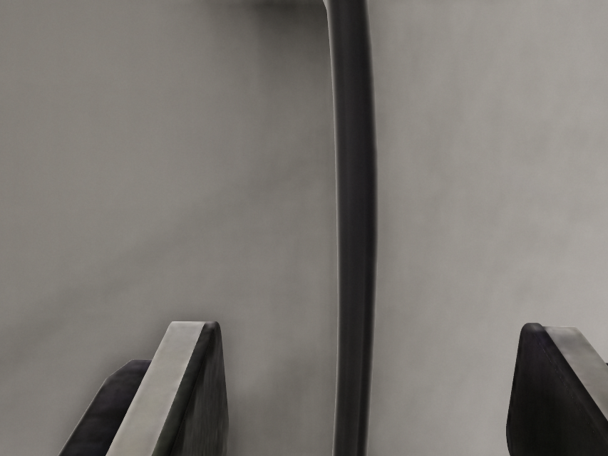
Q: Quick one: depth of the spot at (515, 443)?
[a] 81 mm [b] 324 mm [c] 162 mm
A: a
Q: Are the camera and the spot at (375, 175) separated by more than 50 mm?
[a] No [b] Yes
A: b
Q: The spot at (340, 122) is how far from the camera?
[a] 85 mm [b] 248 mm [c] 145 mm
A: a
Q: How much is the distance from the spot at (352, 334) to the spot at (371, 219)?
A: 17 mm
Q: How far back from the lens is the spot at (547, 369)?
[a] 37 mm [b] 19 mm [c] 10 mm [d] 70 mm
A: d
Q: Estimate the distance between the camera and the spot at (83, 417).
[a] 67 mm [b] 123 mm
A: a
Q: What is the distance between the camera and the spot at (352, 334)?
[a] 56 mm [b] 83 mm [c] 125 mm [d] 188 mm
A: b
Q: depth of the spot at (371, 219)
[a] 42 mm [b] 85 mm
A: b
